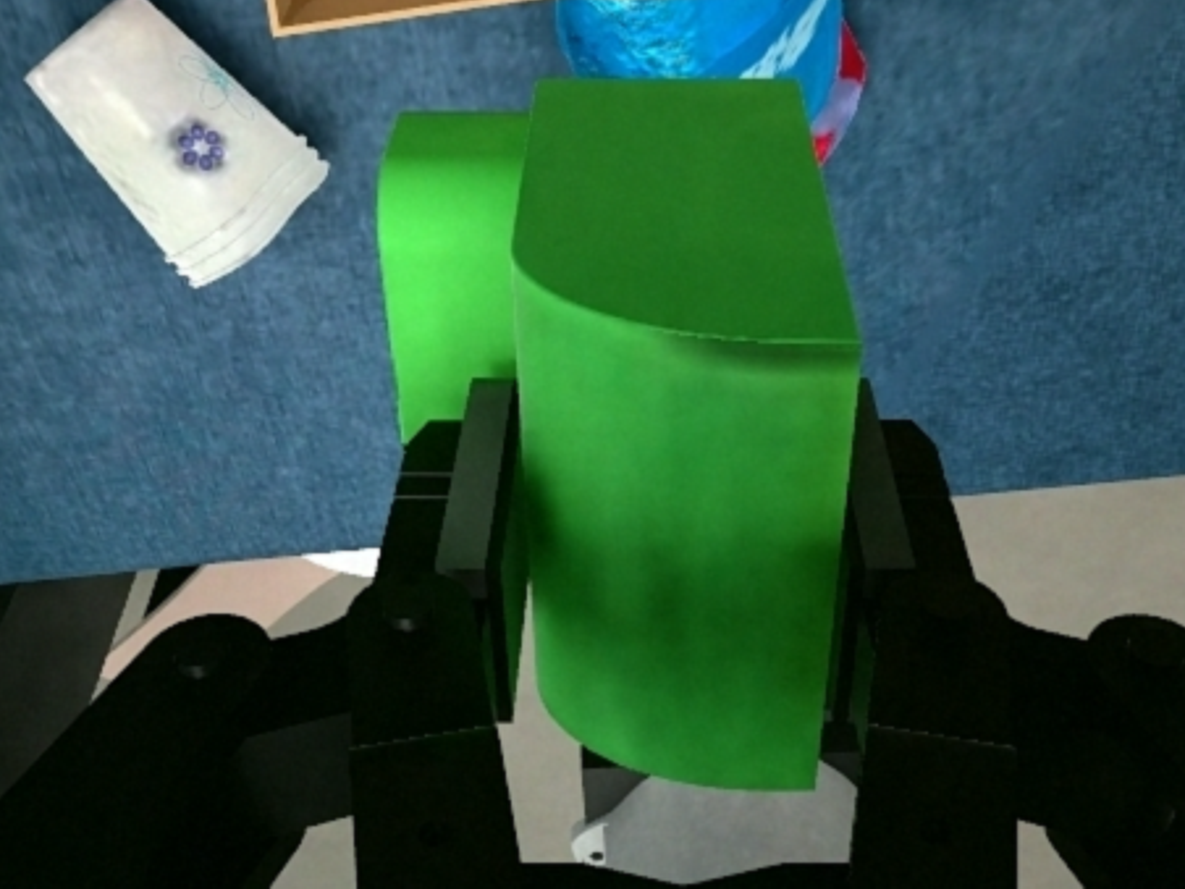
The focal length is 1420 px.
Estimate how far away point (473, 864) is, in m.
0.105
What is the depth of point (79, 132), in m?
0.505
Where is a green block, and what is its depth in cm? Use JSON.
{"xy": [667, 507], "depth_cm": 14.6}
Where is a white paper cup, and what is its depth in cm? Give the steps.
Pixel: (229, 158)
Edges: (87, 21), (269, 240)
Size in pixels = sqrt((269 - 87)^2 + (240 - 21)^2) = 285 px
Real size: about 9.5 cm
Depth = focal length * real size / size in pixels = 1420 * 9.5 / 285 = 47.3 cm
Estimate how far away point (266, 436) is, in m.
0.649
